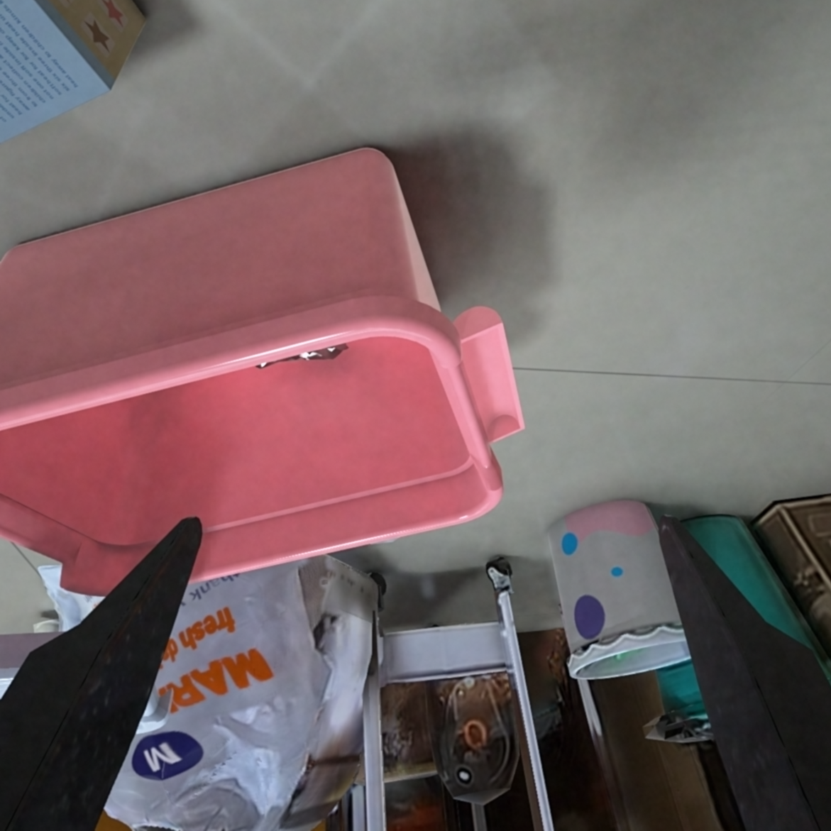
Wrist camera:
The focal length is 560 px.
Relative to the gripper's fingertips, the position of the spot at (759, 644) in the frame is lower.
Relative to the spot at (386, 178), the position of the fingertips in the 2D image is lower.
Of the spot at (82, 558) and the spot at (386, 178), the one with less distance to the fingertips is the spot at (386, 178).
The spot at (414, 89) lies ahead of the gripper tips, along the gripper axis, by 9 inches.
